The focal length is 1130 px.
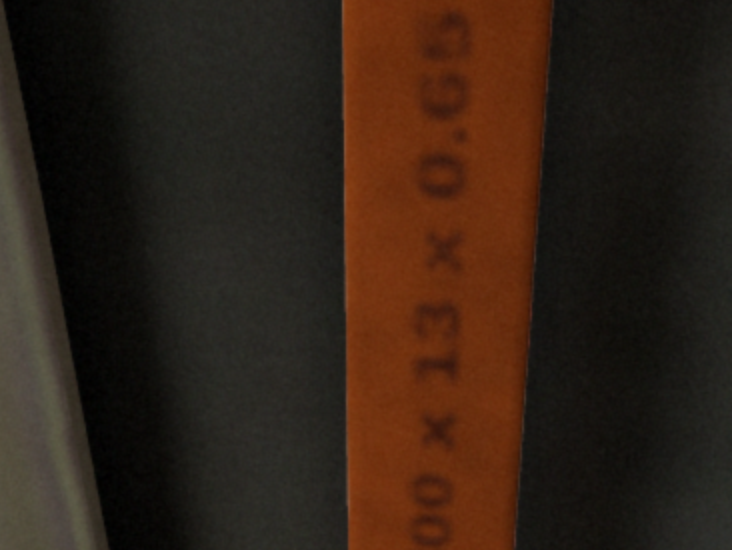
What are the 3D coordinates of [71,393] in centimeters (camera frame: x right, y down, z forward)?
(-2.6, 1.1, 10.2)

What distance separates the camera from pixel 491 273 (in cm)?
8.7

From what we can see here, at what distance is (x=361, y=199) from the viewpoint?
0.283ft

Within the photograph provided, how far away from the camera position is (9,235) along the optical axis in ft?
0.314

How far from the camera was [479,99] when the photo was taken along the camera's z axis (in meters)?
0.082

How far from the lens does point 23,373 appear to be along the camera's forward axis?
10.0 centimetres

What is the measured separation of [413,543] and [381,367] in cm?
1.7

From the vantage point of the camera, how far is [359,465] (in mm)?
95

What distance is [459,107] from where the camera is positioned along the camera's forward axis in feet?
0.271

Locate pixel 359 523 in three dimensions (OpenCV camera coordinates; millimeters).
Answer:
(-1, 22, 98)

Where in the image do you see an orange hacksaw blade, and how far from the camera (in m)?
(447, 293), 0.088 m

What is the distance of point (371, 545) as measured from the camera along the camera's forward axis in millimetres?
98
